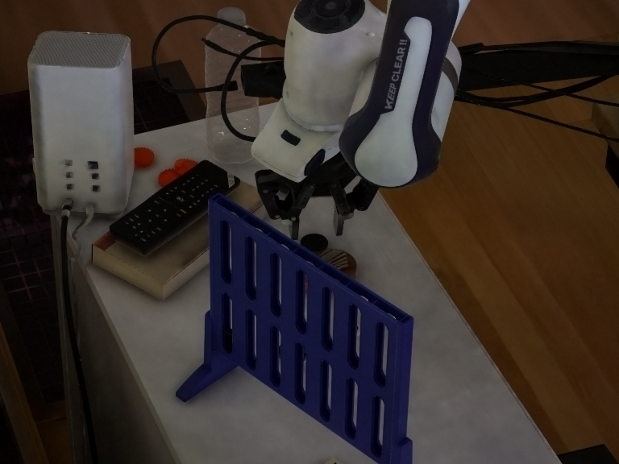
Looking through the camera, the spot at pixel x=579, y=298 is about 11 feet away.
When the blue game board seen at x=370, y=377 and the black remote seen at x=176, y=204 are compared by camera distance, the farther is the black remote.
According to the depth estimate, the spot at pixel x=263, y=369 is 7 feet from the camera.
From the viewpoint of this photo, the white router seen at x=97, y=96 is 8 feet away.
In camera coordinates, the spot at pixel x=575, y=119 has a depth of 12 feet.
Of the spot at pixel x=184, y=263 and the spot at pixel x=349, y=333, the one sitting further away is the spot at pixel x=184, y=263.
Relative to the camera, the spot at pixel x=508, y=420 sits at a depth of 7 feet.
